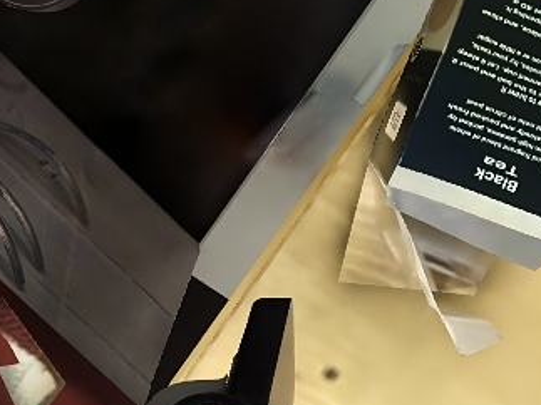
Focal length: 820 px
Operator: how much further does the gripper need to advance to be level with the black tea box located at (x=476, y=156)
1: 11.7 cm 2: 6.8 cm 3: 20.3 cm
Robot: 1
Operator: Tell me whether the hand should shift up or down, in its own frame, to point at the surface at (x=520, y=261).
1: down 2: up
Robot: 1
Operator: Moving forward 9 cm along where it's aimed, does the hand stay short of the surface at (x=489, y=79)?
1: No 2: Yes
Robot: 2
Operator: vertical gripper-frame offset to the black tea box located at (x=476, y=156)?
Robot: up: 0.3 cm
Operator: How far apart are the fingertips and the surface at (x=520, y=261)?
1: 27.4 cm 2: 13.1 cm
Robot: 2
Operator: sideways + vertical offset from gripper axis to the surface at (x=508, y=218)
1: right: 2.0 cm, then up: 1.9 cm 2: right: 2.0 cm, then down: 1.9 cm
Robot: 2
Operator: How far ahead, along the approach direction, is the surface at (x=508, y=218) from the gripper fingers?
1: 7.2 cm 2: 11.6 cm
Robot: 2
